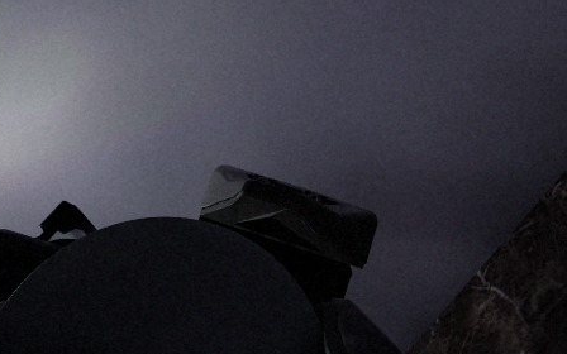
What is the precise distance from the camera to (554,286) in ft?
1.58

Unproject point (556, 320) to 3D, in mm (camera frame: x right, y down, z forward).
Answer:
(245, 129, 449)

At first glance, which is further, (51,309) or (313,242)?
(313,242)

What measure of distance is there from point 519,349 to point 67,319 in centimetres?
49.4

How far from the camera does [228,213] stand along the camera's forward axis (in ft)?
0.53

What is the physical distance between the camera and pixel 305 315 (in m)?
0.07

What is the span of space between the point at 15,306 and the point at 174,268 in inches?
0.91

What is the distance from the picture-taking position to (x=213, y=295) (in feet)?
0.24

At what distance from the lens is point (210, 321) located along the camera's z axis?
7.2cm

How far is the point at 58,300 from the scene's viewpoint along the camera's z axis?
0.239ft

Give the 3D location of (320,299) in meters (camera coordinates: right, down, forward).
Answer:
(0.015, 0.051, 0.207)

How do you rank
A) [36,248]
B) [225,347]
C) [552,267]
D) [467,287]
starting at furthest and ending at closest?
[467,287] > [552,267] > [36,248] > [225,347]

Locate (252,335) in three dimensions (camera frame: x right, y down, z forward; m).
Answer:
(-0.004, 0.023, 0.072)

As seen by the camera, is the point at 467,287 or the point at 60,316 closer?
the point at 60,316

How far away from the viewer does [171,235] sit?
0.08 m

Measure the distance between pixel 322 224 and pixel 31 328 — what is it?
87mm

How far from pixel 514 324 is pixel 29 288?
0.52 meters

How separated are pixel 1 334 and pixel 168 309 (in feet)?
0.08

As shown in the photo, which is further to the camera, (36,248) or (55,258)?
(36,248)

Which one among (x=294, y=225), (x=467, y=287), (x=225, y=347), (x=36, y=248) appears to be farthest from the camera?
(x=467, y=287)

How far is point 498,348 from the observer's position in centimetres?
50.3

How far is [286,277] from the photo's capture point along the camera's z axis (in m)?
0.07
